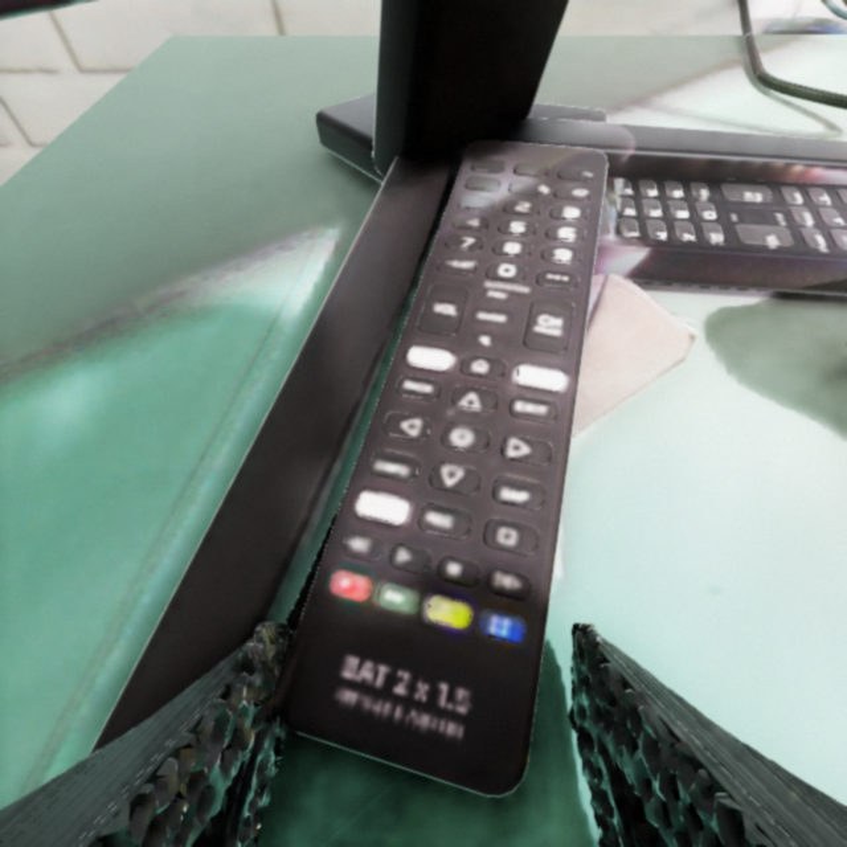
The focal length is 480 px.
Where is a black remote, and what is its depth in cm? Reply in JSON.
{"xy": [492, 307], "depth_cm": 12.4}
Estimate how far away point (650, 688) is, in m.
0.070
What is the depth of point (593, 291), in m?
0.165
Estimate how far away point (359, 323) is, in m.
0.129
